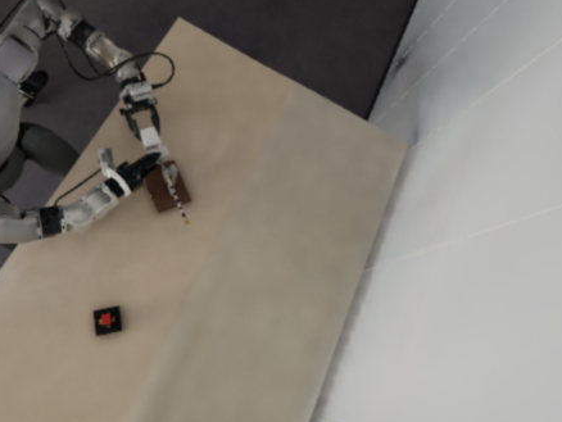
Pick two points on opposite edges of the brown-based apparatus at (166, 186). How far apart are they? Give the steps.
Real span ≈ 9.0 cm
Opposite edges: (150, 194), (182, 180)
Span in the image = √((182 - 150)² + (194 - 180)²) = 35 px
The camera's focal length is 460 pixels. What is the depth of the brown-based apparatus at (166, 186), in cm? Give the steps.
Depth = focal length · real span / span in the image = 460 · 9.0 / 35 = 118.3 cm
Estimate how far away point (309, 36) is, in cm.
248.2
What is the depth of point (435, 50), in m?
1.852
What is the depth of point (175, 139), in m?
1.241
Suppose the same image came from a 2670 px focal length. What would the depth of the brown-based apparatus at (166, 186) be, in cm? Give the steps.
Depth = focal length · real span / span in the image = 2670 · 9.0 / 35 = 686.6 cm
